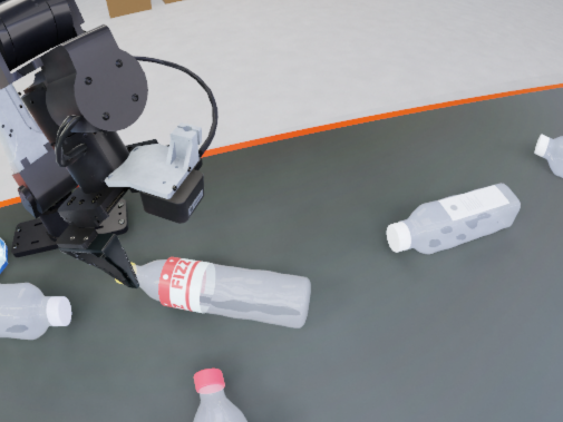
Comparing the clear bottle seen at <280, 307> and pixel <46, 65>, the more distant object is the clear bottle seen at <280, 307>.
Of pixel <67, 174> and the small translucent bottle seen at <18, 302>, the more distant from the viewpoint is pixel <67, 174>.
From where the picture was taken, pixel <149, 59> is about 41.1 cm away.
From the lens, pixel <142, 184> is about 29.0 cm away.
